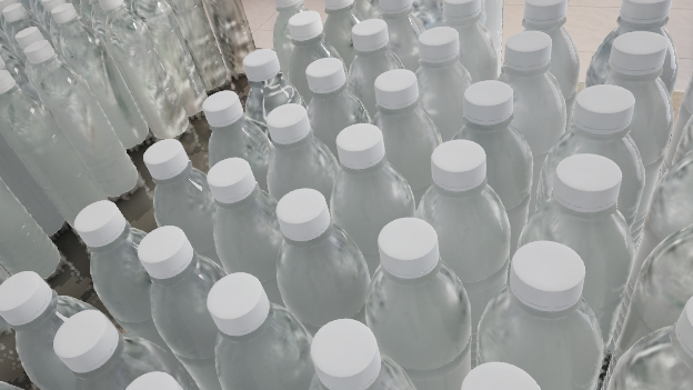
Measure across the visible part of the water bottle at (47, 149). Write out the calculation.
Actual size ≈ 5.7 cm
Opposite edges: (25, 167), (66, 136)
Apparent size = √((66 − 25)² + (167 − 136)²) = 51 px
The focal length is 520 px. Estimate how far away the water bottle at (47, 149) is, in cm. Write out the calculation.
Depth = focal length × actual size ÷ apparent size = 520 × 5.7 ÷ 51 = 58.1 cm
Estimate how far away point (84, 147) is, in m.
0.635
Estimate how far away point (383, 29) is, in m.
0.411
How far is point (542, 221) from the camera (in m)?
0.277
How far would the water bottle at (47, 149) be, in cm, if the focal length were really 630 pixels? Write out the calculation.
Depth = focal length × actual size ÷ apparent size = 630 × 5.7 ÷ 51 = 70.4 cm
